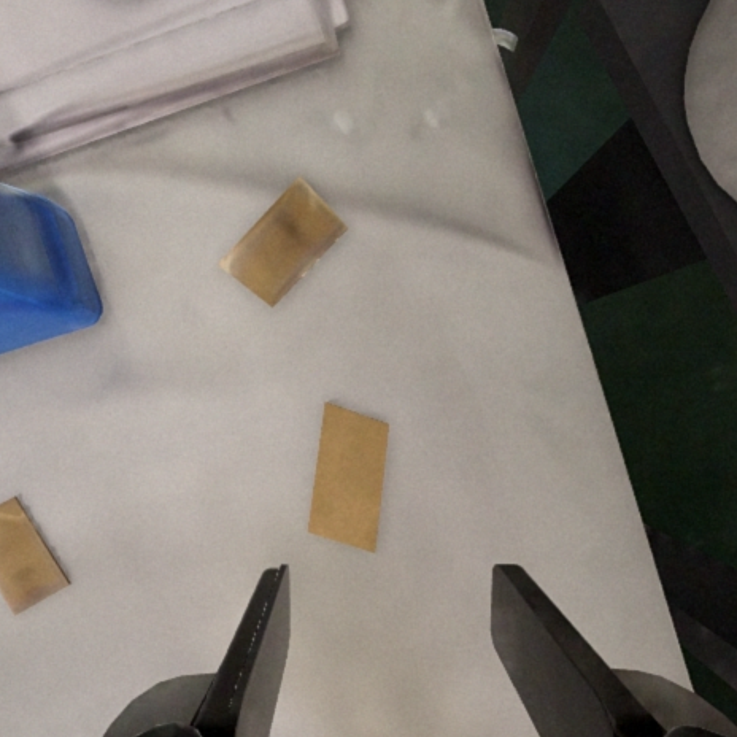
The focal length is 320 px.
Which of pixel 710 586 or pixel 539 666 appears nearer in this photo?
pixel 539 666

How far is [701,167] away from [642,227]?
114 mm

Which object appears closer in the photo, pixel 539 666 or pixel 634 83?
pixel 539 666

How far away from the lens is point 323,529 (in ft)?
0.56

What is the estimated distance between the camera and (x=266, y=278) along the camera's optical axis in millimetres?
182

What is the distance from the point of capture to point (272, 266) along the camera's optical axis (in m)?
0.18

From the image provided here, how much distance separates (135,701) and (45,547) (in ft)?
0.69

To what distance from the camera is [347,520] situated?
6.80 inches

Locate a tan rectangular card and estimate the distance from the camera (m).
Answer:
(353, 450), 0.176 m

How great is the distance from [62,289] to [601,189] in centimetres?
39.6

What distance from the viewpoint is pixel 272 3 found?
18.9 cm

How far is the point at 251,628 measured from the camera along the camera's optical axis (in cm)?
5.1

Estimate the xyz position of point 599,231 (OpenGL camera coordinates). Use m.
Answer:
(0.203, 0.115, -0.323)

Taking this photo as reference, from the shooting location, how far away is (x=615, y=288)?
0.34 meters

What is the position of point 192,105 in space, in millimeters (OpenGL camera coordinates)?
(-101, 140, -189)

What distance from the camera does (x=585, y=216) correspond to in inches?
13.00

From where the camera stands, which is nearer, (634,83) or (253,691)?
(253,691)

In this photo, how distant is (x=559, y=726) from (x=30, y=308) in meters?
0.24
